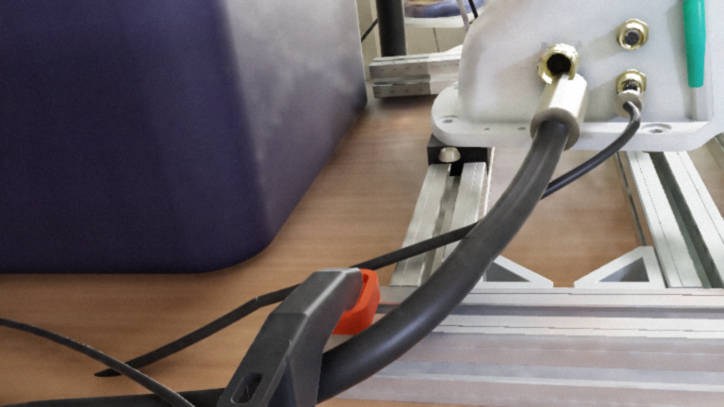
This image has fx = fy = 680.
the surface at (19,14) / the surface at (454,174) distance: 276 mm
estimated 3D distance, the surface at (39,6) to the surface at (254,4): 125 mm
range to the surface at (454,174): 451 mm
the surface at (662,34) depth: 386 mm
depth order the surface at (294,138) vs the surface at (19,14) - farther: the surface at (294,138)
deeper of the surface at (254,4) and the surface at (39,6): the surface at (254,4)
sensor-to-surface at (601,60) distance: 404 mm
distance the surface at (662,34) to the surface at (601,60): 35 mm
